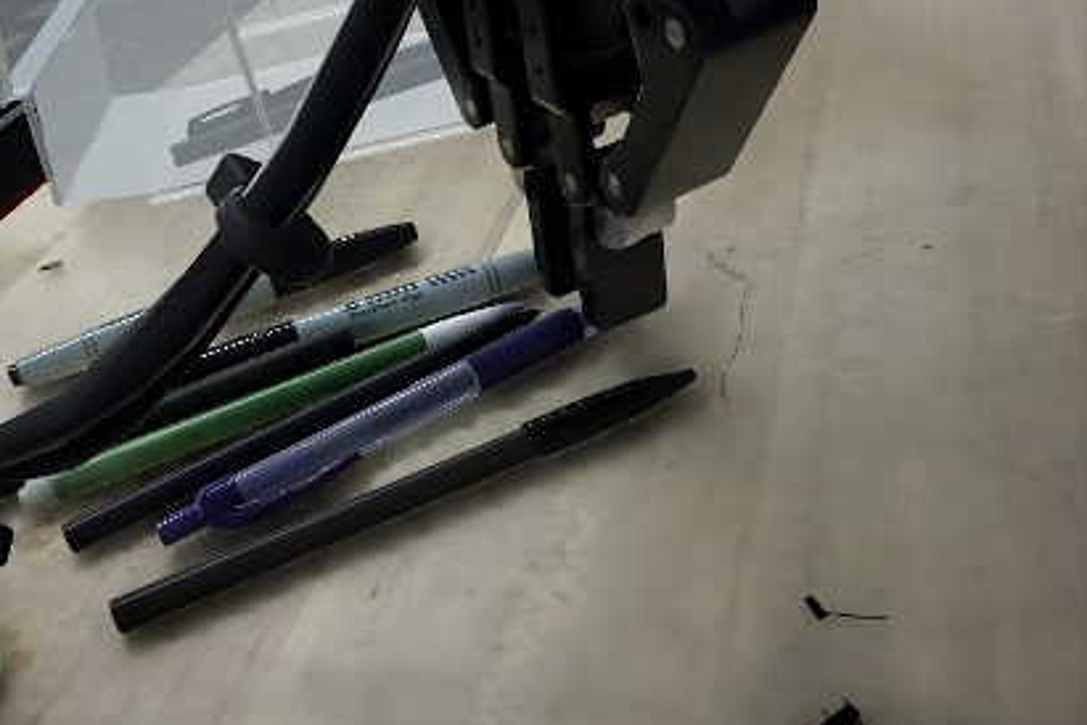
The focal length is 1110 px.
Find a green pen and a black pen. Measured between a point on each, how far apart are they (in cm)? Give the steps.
Green pen: pixel (355, 369), depth ≈ 30.6 cm
Black pen: pixel (466, 467), depth ≈ 26.1 cm
Difference across the image ≈ 3.6 cm
Depth difference = 30.6 - 26.1 = 4.5 cm
Total distance = √(difference across the image² + depth difference²) = √(3.6² + 4.5²) = 5.8 cm
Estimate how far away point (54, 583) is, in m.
0.273
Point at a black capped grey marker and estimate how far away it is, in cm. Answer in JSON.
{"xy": [384, 305], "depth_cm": 32.1}
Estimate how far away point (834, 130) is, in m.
0.370
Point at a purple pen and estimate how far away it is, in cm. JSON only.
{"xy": [263, 485], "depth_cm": 27.2}
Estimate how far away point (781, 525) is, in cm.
23.6
